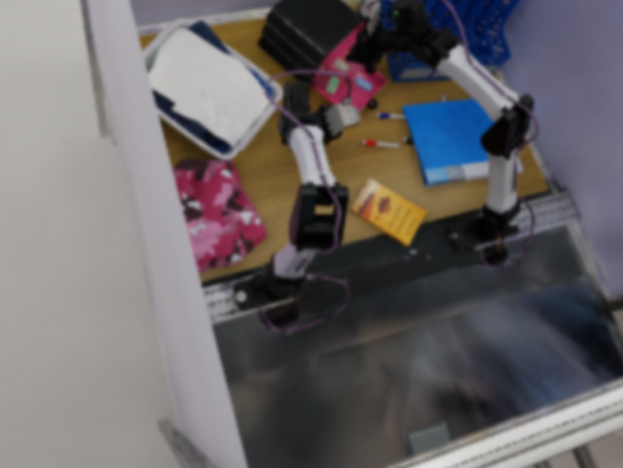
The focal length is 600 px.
Of the point at (x=12, y=196) and the orange book located at (x=403, y=215), is the latter farther from the camera?
no
what is distance of the white basket located at (x=267, y=112) to the camera
1.50 meters
How far away from the viewer does the point at (x=543, y=116) sit?
1.80 meters
How far does the camera sit from the point at (x=135, y=351)?
2.09 meters
